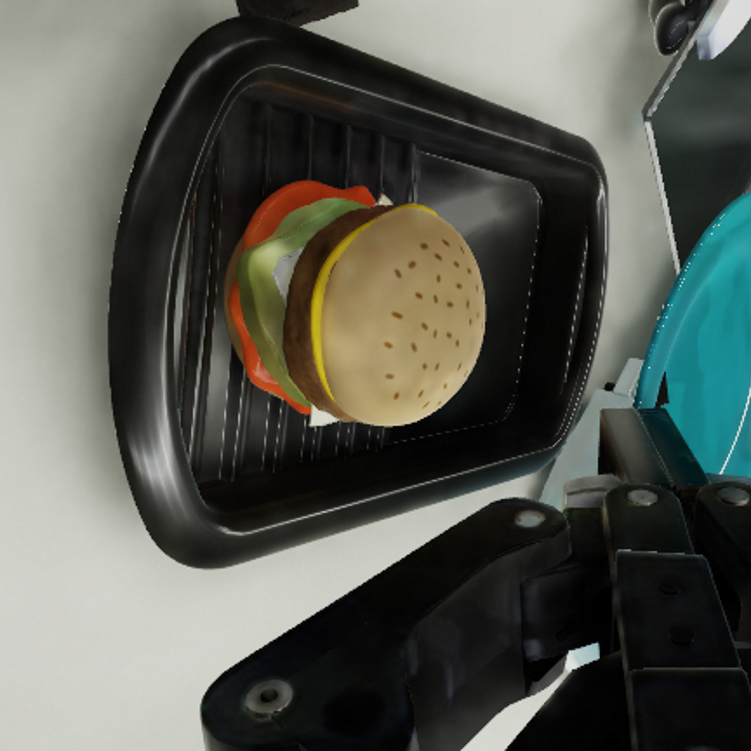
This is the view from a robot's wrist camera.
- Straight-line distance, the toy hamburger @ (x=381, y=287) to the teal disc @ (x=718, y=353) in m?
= 0.091
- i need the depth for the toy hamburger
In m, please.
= 0.217
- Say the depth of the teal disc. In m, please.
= 0.209
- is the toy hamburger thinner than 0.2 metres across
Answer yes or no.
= yes
